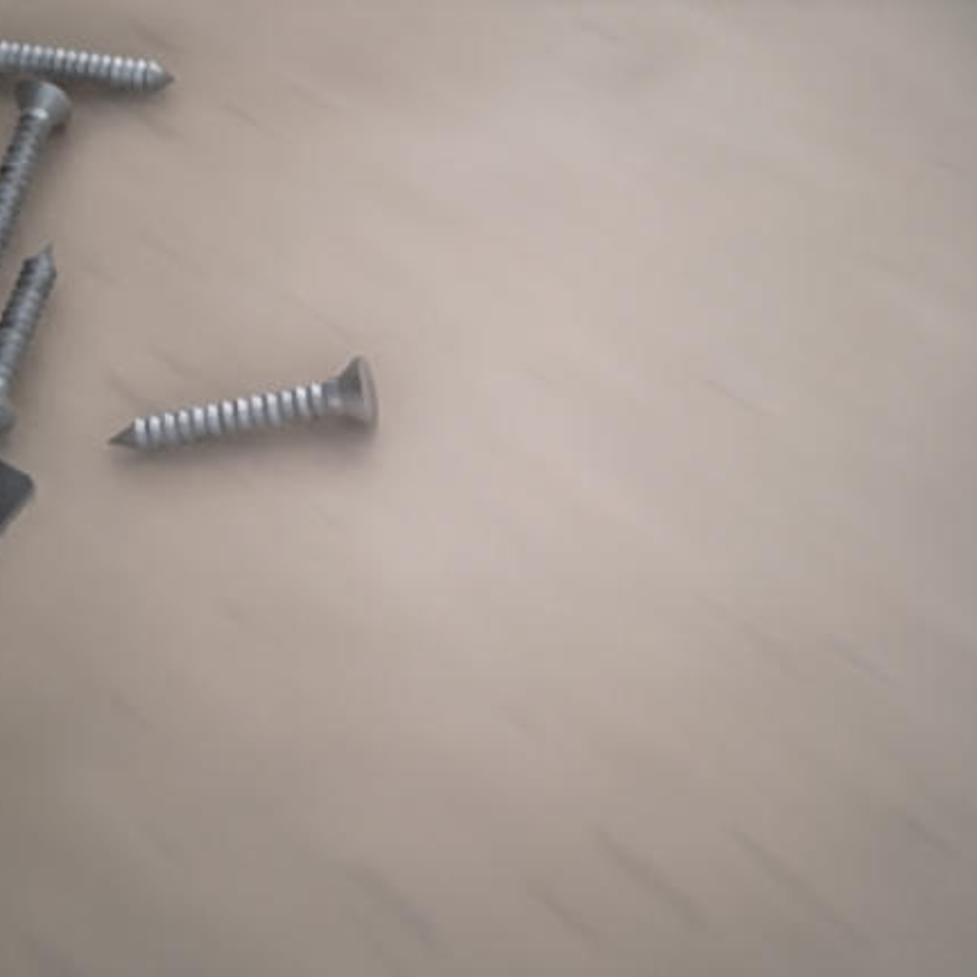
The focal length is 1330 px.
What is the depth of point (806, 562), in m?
0.126
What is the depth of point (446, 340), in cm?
14.5
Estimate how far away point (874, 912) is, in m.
0.109
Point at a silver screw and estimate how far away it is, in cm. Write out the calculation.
Position in the image: (254, 412)
Edges: (141, 452), (375, 388)
Size in pixels = √((375 − 141)² + (452 − 388)²) = 243 px
Real size ≈ 2.6 cm
Depth = focal length × real size / size in pixels = 1330 × 2.6 / 243 = 14.2 cm
